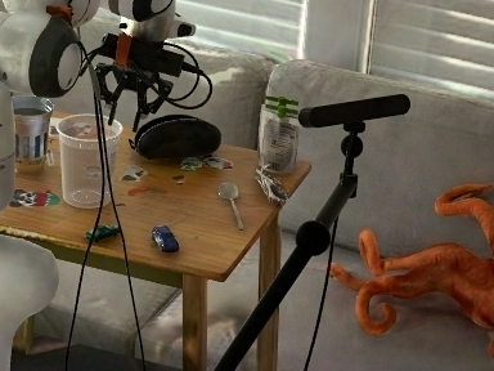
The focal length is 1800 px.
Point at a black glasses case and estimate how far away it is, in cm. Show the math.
Pixel: (166, 133)
Endpoints: (133, 138), (221, 135)
Apparent size = √((221 - 133)² + (138 - 135)²) = 88 px
Real size ≈ 16.4 cm
Distance = focal length · real size / apparent size = 1800 · 16.4 / 88 = 335.5 cm
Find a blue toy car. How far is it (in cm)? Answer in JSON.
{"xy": [161, 235], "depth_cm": 304.0}
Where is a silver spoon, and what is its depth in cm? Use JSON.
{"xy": [228, 190], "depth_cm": 324.8}
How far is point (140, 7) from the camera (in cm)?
289.9
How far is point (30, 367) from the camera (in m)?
3.702
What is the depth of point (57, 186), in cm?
324.7
